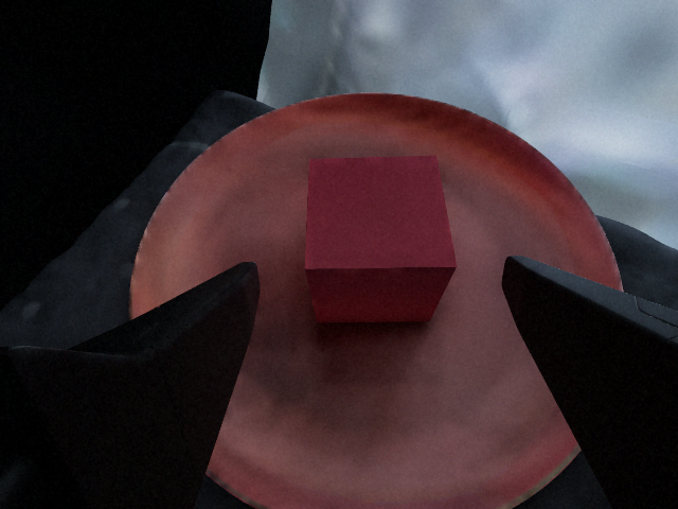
Operator: Follow the gripper's pointing line: does it get within 2.7 centimetres of the spot at pixel (381, 203)? (yes/no)
Robot: Yes
Operator: How far must the fingertips go to be at the spot at pixel (267, 235)? Roughly is fine. Don't use digits.
Robot: Nine centimetres
Operator: Depth estimate for the spot at pixel (381, 203), please. Roughly is fine. Don't use digits.
Robot: Fourteen centimetres
